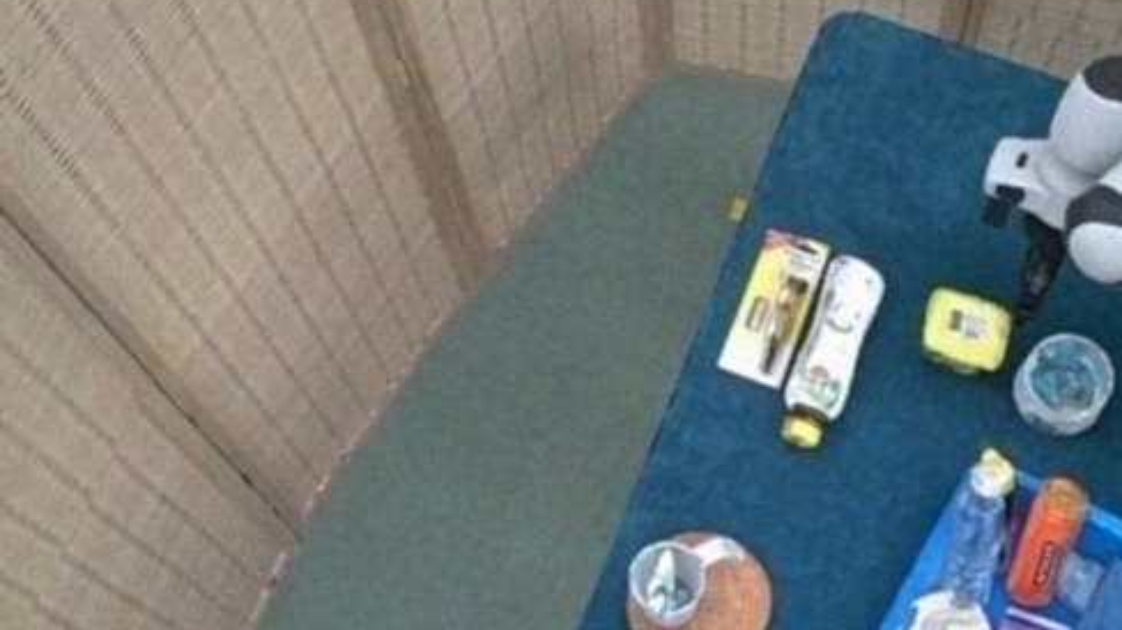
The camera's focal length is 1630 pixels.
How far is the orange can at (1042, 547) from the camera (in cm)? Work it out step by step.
Real size ≈ 14.6 cm
Endpoints: (1020, 602), (1071, 481)
Size in the image = √((1071 - 1020)² + (602 - 481)²) = 131 px
Distance from the camera = focal length × real size / size in the image = 1630 × 14.6 / 131 = 181.7 cm
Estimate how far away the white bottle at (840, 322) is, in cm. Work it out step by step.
Real size ≈ 19.4 cm
Endpoints: (807, 418), (862, 262)
Size in the image = √((862 - 807)² + (418 - 262)²) = 165 px
Distance from the camera = focal length × real size / size in the image = 1630 × 19.4 / 165 = 191.6 cm
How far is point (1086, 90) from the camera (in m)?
1.514
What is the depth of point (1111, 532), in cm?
178.8
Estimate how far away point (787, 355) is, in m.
1.909
